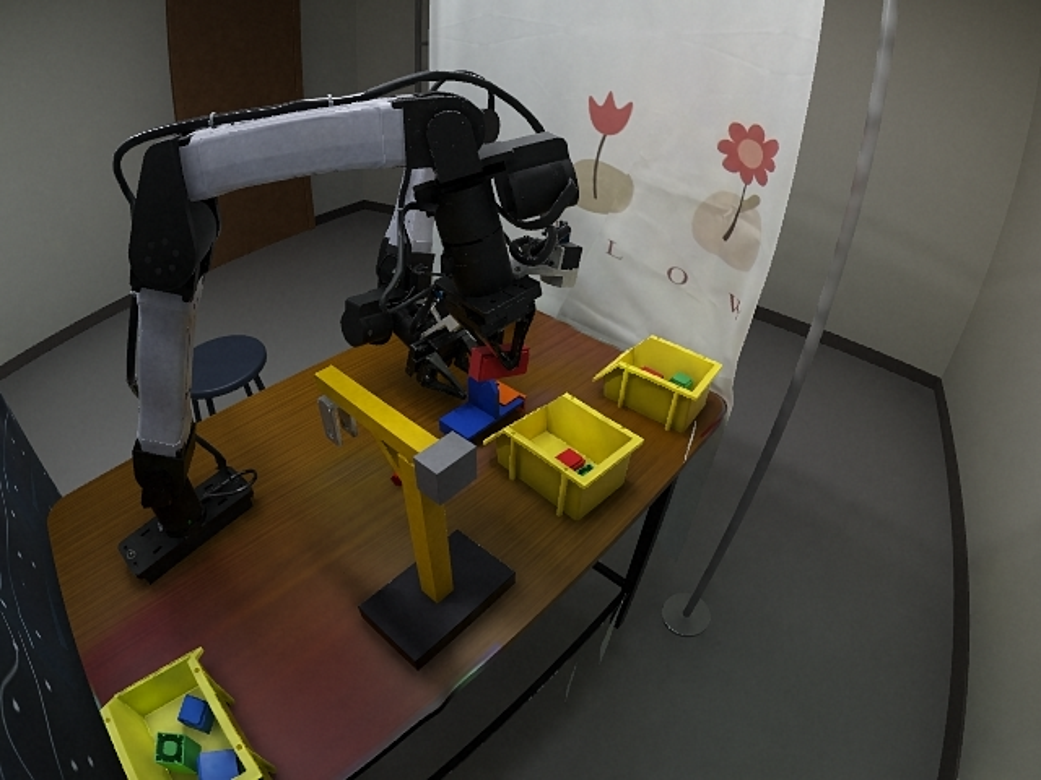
What is the width of the yellow bin near (654,355)? Use cm. roughly 16.5 centimeters
